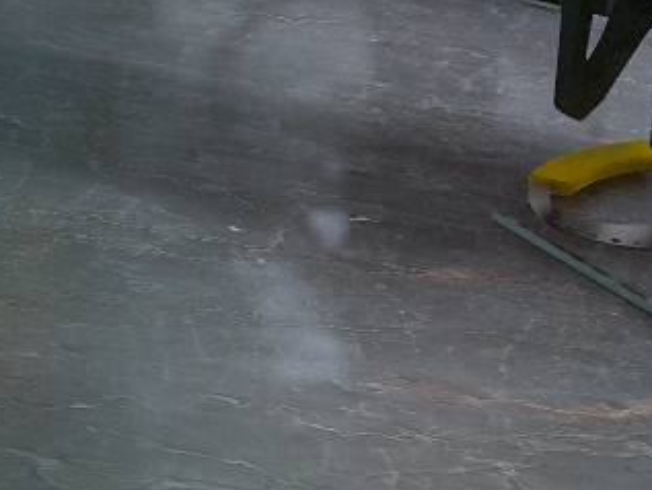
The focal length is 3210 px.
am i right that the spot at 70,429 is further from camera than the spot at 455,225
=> No.
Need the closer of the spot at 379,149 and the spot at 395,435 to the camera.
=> The spot at 395,435.
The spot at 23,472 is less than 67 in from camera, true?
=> Yes.
